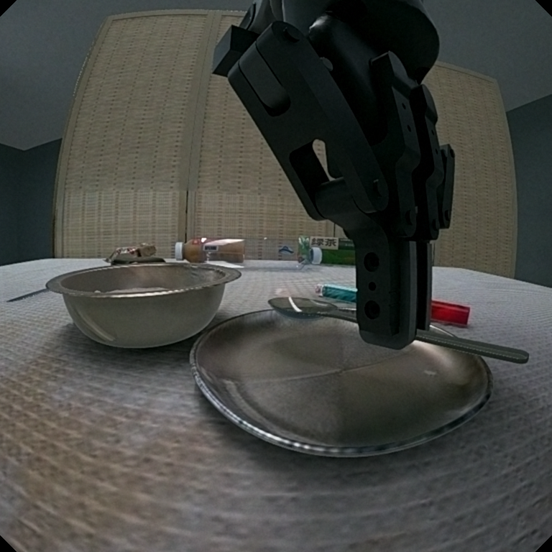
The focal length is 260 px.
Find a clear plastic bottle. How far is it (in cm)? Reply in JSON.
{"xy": [252, 255], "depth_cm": 46.2}
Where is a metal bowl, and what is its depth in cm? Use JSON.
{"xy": [160, 313], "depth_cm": 11.8}
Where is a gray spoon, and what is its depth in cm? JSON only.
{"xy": [433, 338], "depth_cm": 7.6}
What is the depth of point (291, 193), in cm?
80.4
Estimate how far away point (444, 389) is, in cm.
9.1
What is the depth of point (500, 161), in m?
0.808
